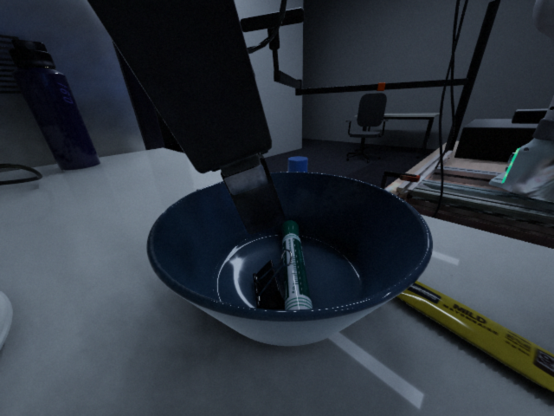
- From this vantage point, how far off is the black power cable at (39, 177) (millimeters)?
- 443 mm.
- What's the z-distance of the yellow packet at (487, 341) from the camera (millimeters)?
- 119 mm.
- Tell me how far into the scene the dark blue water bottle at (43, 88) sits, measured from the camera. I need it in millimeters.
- 484 mm.
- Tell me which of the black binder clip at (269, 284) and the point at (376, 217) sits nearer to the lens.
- The black binder clip at (269, 284).
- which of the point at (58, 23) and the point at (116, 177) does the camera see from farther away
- The point at (58, 23).
